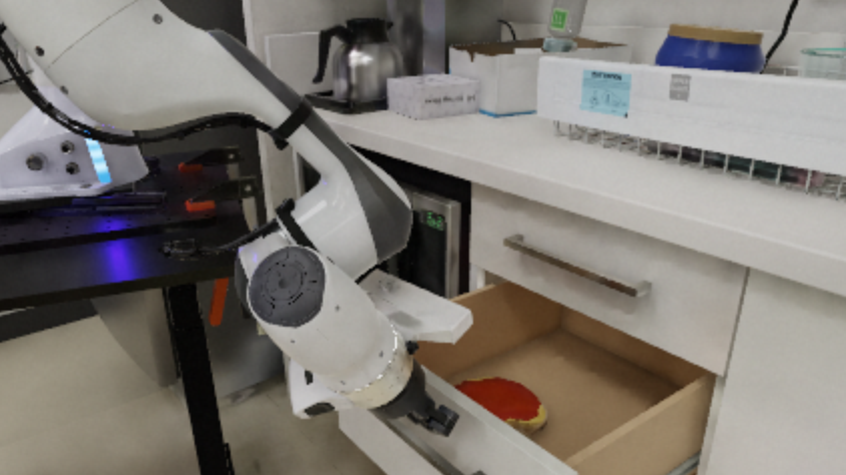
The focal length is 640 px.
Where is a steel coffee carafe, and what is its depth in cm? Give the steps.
Location: (371, 57)
Endpoints: (319, 60), (402, 60)
Size in pixels = 402 - 319 = 83 px
True size ≈ 18.7 cm
Depth = focal length × true size / size in pixels = 640 × 18.7 / 83 = 144.2 cm
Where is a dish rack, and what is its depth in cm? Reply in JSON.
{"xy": [704, 105], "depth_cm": 83.9}
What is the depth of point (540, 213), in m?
0.952
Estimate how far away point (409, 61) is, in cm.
150.6
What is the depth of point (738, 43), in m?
1.045
